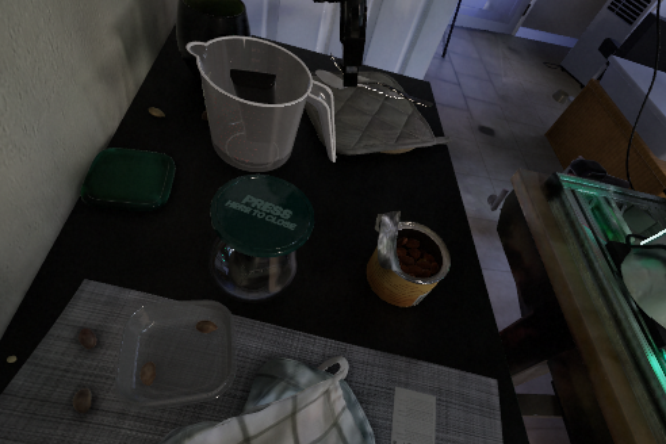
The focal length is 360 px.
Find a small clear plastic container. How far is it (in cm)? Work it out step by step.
Location: (209, 368)
Edge pixels: (174, 300), (174, 405)
Size in the image = 405 − 300 = 105 px
Real size ≈ 9.0 cm
Distance from the camera = focal length × real size / size in the image = 360 × 9.0 / 105 = 30.9 cm
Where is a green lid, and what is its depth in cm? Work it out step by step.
Location: (257, 202)
Edge pixels: (209, 215), (314, 215)
Size in the image = 314 − 209 = 105 px
Real size ≈ 8.6 cm
Distance from the camera = focal length × real size / size in the image = 360 × 8.6 / 105 = 29.5 cm
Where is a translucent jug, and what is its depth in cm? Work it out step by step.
Location: (272, 125)
Edge pixels: (254, 38), (273, 169)
Size in the image = √((273 − 254)² + (169 − 38)²) = 132 px
Real size ≈ 16.2 cm
Distance from the camera = focal length × real size / size in the image = 360 × 16.2 / 132 = 44.2 cm
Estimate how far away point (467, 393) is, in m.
0.39
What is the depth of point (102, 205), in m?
0.39
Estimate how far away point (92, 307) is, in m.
0.33
